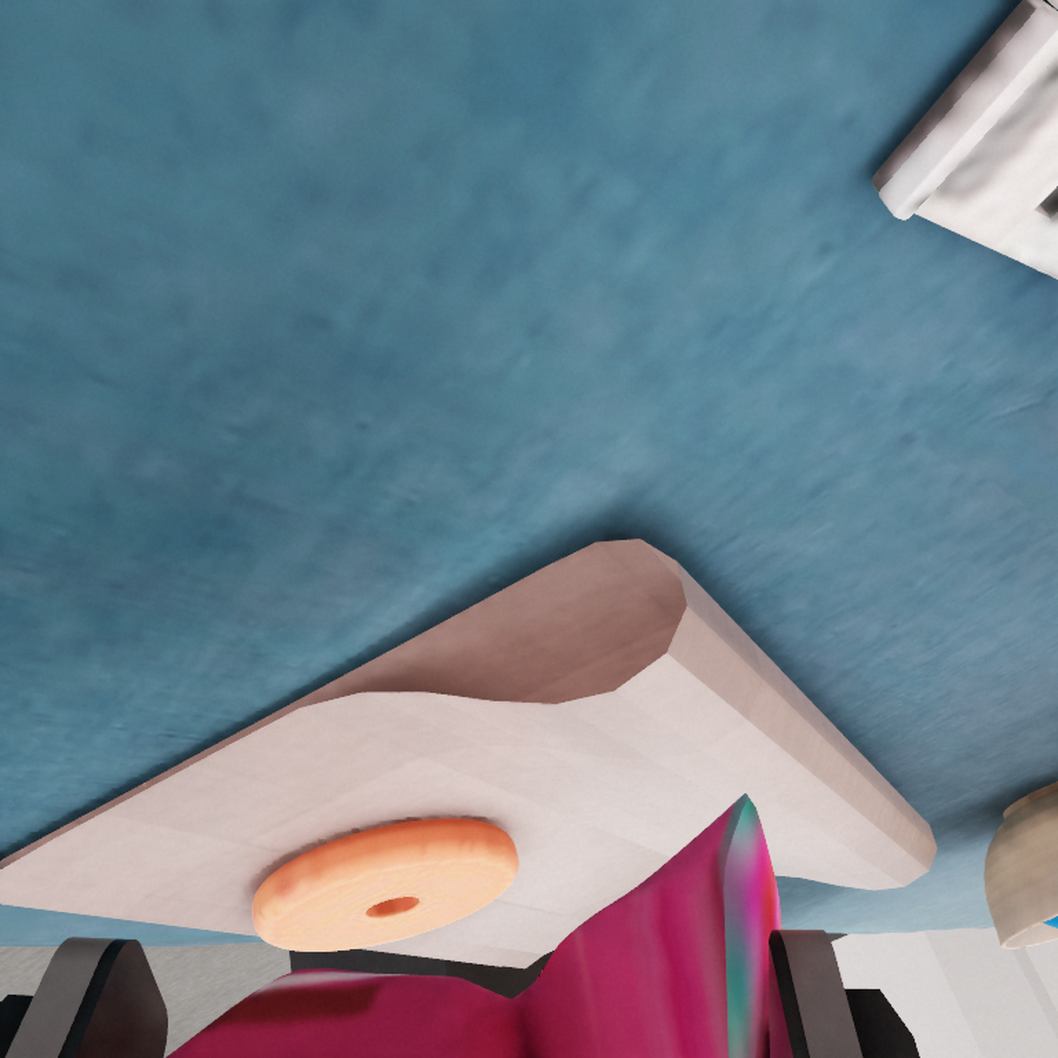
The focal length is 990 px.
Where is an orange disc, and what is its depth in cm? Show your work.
Position in the image: (327, 901)
Edge pixels: (253, 917), (516, 851)
Size in pixels = √((516 − 253)² + (917 − 851)²) = 271 px
Real size ≈ 8.2 cm
Depth = focal length × real size ÷ size in pixels = 990 × 8.2 ÷ 271 = 30.0 cm
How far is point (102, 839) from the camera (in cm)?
25.5
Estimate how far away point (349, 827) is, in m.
0.290
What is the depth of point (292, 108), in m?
0.118
